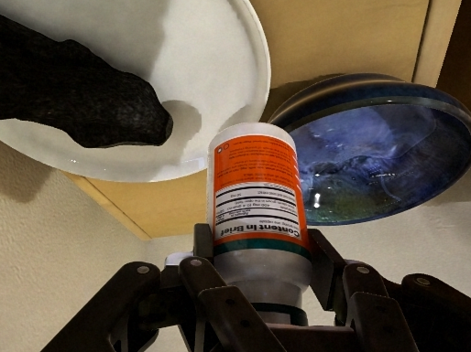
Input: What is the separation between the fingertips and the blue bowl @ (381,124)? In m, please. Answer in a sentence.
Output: That's about 0.220 m.
